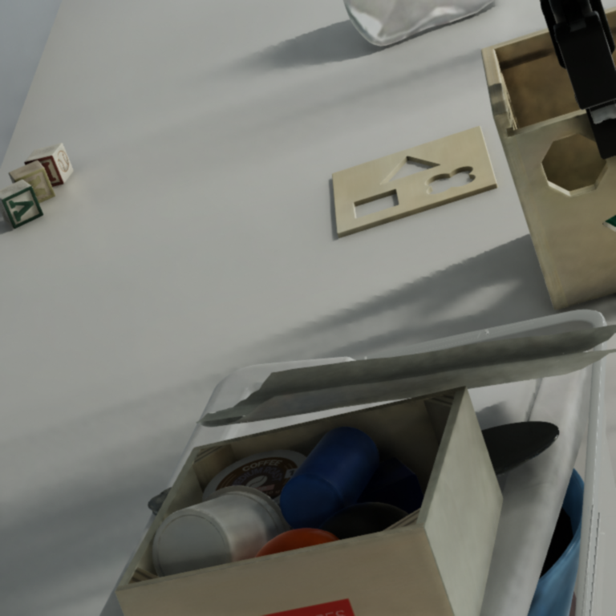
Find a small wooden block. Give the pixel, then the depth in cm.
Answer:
(14, 206), 185.9 cm

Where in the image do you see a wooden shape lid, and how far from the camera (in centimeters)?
[443,151], 167.5 centimeters

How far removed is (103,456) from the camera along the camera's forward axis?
1.388 meters

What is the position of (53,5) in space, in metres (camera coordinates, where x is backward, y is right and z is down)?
(-2.525, -0.307, -0.365)

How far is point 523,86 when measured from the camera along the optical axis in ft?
4.703

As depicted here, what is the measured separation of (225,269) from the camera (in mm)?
1615

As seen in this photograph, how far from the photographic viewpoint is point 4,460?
4.706ft

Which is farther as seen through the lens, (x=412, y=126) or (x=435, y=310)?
(x=412, y=126)

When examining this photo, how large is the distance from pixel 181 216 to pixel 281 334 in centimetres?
30.9

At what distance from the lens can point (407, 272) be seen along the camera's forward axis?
58.85 inches

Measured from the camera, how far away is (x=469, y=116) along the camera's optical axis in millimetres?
1739

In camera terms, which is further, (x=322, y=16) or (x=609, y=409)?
(x=322, y=16)

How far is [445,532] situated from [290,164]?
3.217 feet

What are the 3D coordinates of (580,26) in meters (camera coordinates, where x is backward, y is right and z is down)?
(-1.223, 0.159, -0.165)

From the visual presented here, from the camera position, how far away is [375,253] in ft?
5.071

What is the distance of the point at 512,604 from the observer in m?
0.852

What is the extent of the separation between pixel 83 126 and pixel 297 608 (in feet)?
4.298

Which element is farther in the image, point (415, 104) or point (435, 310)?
point (415, 104)

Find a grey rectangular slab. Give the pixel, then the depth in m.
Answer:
[416,367], 0.914 m

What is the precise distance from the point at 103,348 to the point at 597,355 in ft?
2.202
